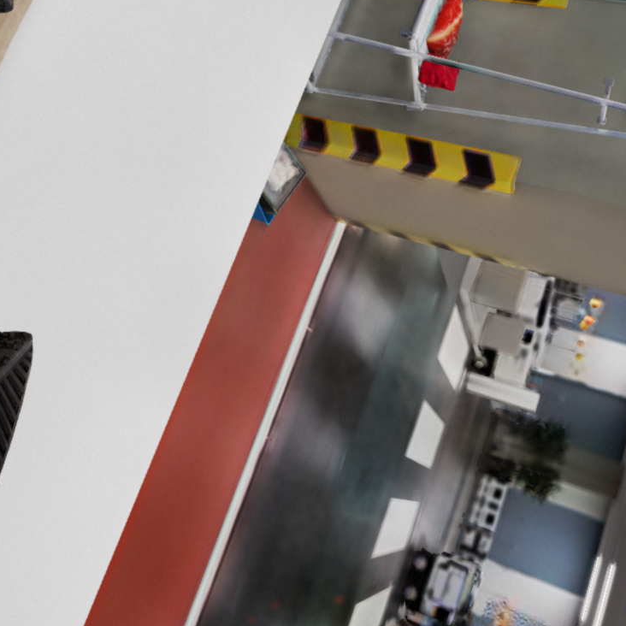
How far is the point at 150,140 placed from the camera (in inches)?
18.36

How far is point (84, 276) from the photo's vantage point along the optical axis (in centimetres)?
44.6

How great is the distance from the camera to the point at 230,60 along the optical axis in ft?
1.72

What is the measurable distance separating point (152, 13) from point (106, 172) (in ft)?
0.33

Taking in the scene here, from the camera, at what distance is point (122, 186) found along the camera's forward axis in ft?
1.49

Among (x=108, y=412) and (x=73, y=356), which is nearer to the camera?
(x=73, y=356)

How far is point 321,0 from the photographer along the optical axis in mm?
628

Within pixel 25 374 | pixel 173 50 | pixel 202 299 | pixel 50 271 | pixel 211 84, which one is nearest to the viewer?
pixel 25 374

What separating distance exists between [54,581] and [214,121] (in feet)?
1.15

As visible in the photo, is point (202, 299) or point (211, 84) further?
point (202, 299)

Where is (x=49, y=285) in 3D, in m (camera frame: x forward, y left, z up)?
(0.420, 0.155, 0.016)

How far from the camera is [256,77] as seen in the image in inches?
22.24

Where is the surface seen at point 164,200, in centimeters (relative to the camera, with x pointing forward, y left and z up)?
(50.0, 10.4, 7.9)

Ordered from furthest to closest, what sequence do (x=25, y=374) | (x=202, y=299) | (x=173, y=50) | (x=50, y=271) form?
(x=202, y=299) → (x=173, y=50) → (x=50, y=271) → (x=25, y=374)

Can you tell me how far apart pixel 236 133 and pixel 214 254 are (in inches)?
3.90

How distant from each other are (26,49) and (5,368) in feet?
0.83

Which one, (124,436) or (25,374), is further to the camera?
(124,436)

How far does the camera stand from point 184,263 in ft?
1.80

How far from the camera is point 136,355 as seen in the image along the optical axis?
0.53 metres

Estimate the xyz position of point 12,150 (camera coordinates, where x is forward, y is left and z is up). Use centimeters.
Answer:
(36.6, 15.5, 8.4)

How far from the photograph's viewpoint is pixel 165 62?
1.495 ft

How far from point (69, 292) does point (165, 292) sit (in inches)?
4.12

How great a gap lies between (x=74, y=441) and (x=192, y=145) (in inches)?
8.71
